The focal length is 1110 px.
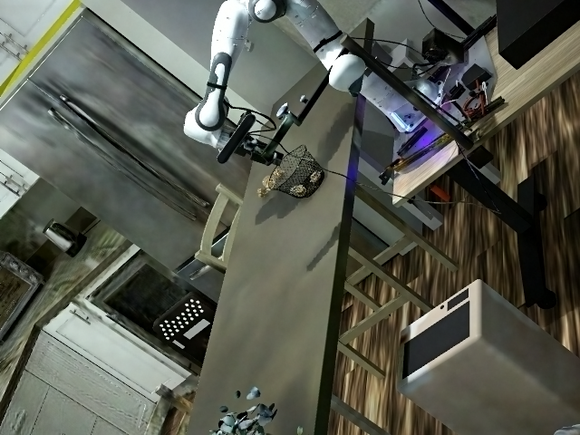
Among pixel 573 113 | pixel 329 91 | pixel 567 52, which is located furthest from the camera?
pixel 573 113

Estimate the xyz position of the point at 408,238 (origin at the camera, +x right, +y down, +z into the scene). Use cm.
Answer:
(48.2, 8.7, 450.3)

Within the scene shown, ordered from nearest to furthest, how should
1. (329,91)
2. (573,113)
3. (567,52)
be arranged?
(567,52) → (329,91) → (573,113)

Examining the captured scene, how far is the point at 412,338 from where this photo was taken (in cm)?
328.6

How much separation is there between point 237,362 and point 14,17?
2028 mm

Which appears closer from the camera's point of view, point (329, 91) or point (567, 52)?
point (567, 52)

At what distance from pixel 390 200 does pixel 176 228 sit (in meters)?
0.98

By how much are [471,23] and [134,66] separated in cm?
157.4

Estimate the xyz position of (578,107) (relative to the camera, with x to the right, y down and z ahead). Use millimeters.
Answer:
(1199, -457, 4591)

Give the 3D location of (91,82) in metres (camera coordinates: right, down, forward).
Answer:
(-0.825, -0.558, 4.582)

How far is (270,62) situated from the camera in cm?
493.5

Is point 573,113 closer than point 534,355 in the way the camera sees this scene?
No

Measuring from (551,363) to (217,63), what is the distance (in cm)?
140.2

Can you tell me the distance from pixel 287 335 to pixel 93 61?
1821mm

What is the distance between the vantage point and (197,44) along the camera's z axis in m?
4.60

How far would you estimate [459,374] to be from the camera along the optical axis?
3.12 meters

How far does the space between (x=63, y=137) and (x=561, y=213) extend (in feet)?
6.94

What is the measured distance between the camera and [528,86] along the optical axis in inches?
132.88

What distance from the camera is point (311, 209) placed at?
3.66 meters

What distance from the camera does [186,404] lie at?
3678 millimetres

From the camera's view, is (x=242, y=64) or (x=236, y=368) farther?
(x=242, y=64)

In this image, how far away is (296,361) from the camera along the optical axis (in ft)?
10.04

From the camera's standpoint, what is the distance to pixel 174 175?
15.825 ft
